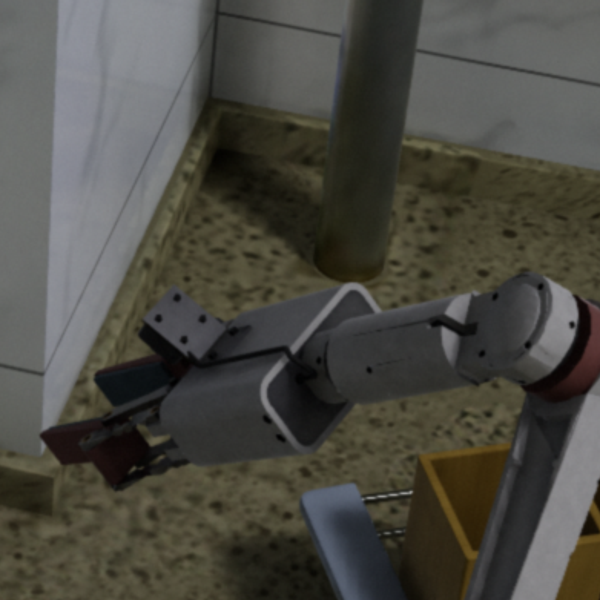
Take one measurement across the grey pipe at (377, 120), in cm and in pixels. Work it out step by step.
Physical span ≈ 5.0 cm
Edges: (331, 114), (404, 125)
Span in the image = √((404 − 331)² + (125 − 114)²) = 74 px
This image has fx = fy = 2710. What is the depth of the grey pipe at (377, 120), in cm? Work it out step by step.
Depth = focal length × physical span / span in the image = 2710 × 5.0 / 74 = 183.1 cm
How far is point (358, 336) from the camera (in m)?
1.213
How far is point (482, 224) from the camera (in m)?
1.980
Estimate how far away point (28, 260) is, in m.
1.632
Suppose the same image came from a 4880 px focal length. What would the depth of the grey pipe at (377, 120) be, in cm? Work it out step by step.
Depth = focal length × physical span / span in the image = 4880 × 5.0 / 74 = 329.7 cm
